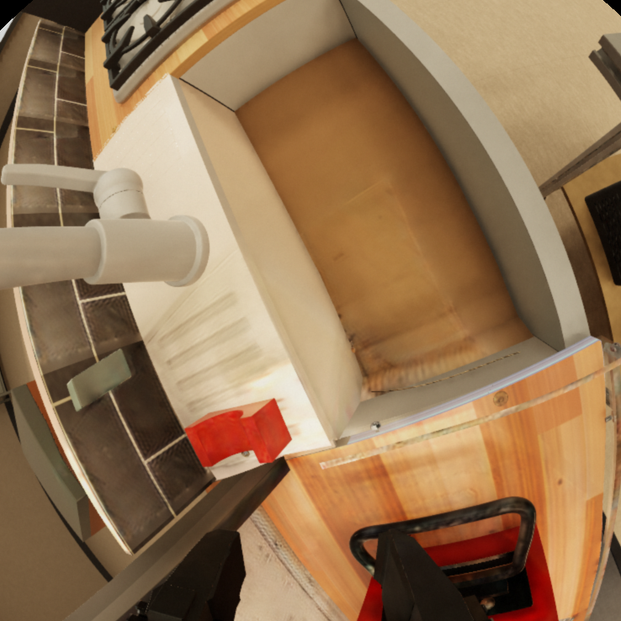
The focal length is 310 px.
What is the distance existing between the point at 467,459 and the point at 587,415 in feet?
0.254

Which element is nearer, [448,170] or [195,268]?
[195,268]

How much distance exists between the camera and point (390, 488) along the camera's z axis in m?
0.162

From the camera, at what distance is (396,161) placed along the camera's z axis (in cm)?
23.7

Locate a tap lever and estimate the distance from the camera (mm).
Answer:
[48,177], 118 mm

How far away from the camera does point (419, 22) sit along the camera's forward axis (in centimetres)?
52.8

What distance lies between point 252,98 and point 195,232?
7.56 inches

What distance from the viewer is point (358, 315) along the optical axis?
0.270 m

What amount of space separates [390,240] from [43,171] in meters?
0.260

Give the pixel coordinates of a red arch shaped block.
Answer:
[273,437]

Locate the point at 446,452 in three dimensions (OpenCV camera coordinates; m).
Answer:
(0.077, 0.079, 0.147)

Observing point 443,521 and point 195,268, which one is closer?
point 443,521

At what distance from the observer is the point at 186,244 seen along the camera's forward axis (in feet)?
0.569

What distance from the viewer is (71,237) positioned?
0.357 ft

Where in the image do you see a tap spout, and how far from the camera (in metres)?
[61, 258], 0.104 metres

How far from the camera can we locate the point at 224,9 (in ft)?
0.524

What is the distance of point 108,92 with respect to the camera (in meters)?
0.220

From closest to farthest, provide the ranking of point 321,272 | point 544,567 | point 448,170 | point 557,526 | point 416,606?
point 416,606
point 544,567
point 557,526
point 448,170
point 321,272

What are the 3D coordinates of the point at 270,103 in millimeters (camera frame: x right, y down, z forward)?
(-41, -209, 260)

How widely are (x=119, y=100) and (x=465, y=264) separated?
0.349 meters
